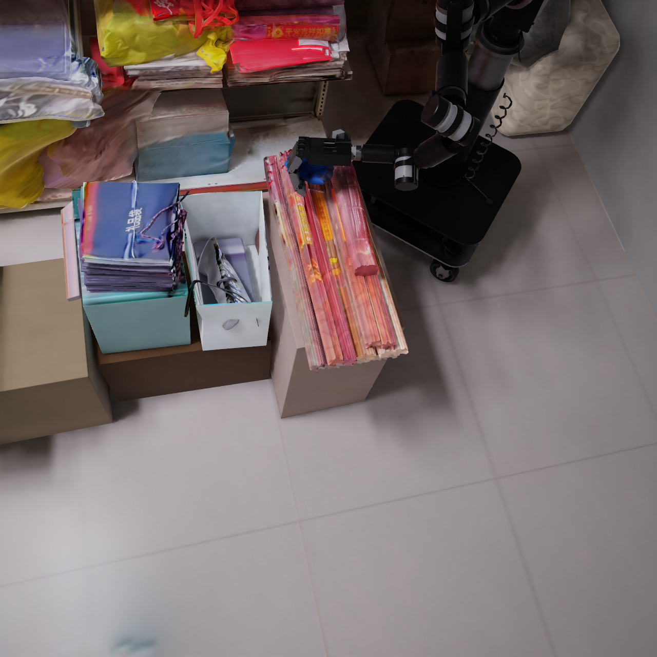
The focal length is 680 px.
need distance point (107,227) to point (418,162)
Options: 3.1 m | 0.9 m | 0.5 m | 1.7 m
0.9 m
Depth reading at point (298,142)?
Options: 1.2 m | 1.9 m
1.9 m
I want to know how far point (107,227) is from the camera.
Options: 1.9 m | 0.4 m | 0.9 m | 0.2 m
1.9 m
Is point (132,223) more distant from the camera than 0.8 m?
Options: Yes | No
Yes
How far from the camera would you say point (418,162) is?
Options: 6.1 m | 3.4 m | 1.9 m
1.9 m
